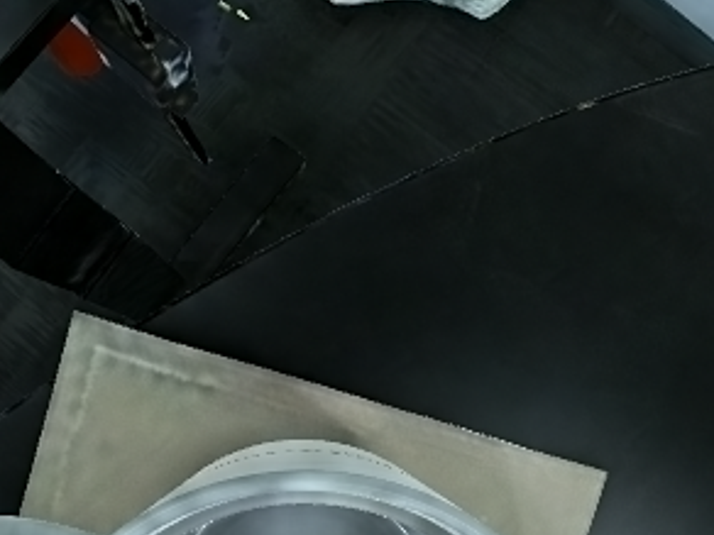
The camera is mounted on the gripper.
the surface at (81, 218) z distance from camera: 599 mm.
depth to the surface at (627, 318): 235 mm.
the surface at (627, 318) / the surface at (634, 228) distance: 29 mm.
